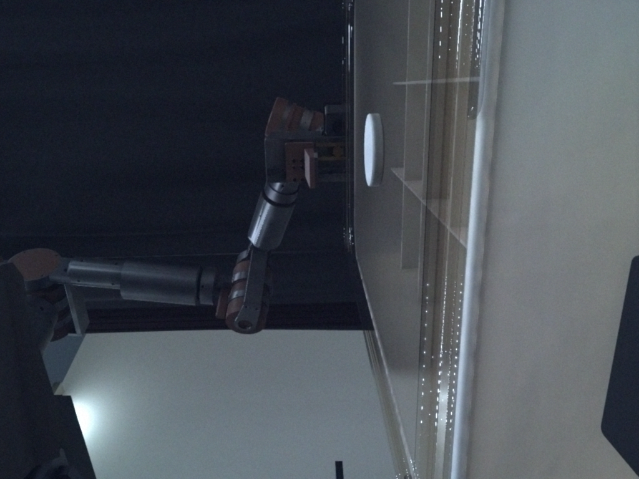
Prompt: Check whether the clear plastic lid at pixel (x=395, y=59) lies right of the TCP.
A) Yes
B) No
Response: A

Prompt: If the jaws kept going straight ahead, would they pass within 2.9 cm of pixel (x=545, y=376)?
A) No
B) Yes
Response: A

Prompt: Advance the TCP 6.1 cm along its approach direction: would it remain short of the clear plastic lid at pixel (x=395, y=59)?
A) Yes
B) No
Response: A

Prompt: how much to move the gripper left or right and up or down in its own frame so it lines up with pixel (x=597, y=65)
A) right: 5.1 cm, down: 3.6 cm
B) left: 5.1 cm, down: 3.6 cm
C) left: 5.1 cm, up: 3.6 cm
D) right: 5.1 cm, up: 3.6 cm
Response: D

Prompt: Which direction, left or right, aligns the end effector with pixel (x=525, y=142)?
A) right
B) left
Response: A

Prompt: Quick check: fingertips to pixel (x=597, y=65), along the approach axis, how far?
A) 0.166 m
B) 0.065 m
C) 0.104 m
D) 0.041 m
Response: D

